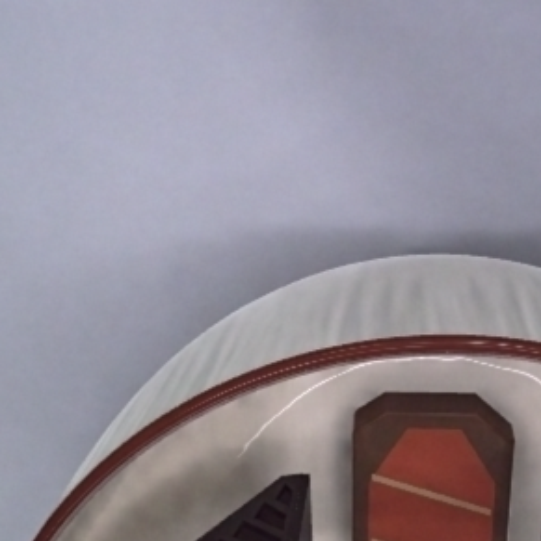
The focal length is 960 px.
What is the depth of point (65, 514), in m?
0.105
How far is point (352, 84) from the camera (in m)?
0.156
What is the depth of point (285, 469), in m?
0.166
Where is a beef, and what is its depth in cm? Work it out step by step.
Location: (400, 536)
Endpoints: (351, 503), (511, 503)
Size in the image = 511 − 351 = 160 px
Physical size ≈ 2.7 cm
Depth = focal length × physical size ÷ size in the image = 960 × 2.7 ÷ 160 = 16.2 cm
